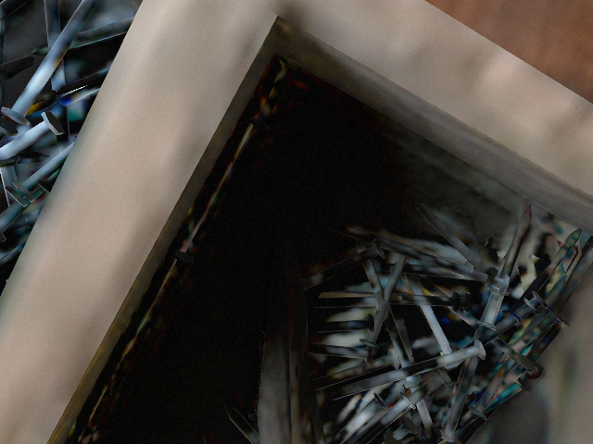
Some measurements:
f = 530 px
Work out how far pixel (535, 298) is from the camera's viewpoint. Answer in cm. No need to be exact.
11 centimeters
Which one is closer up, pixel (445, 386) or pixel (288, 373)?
pixel (288, 373)
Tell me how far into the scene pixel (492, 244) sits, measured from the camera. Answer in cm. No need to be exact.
11 centimeters
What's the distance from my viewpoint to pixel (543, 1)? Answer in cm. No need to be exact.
14 centimeters
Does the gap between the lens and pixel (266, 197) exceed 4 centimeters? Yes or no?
yes
